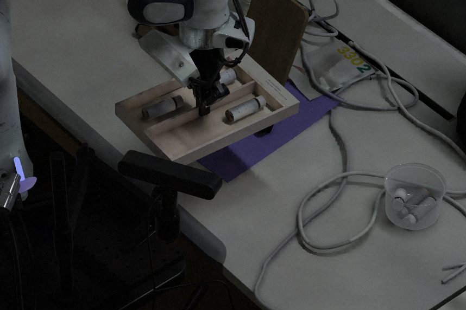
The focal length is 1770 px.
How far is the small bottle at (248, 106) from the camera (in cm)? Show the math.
True size: about 8.0 cm
Edge pixels: (226, 117), (264, 99)
Apparent size = sqrt((264 - 226)^2 + (117 - 99)^2) = 42 px
Distance from the camera = focal length * true size / apparent size = 1770 * 8.0 / 42 = 337.1 cm
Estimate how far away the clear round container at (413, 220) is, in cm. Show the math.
True size: about 12.9 cm
Edge pixels: (415, 162), (415, 229)
Apparent size = 229 - 162 = 67 px
Distance from the camera = focal length * true size / apparent size = 1770 * 12.9 / 67 = 340.8 cm
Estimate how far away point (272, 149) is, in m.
3.42
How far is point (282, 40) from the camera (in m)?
3.38
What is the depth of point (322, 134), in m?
3.46
